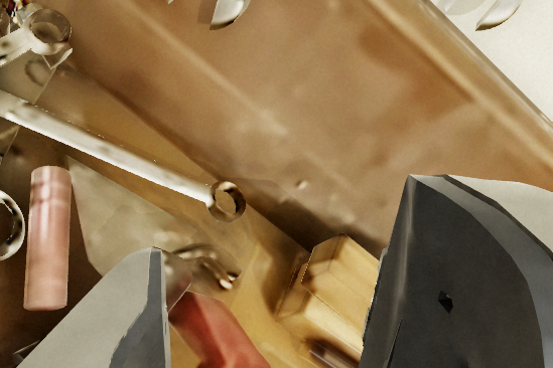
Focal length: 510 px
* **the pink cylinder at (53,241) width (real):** 0.018 m
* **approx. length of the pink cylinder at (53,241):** 0.068 m
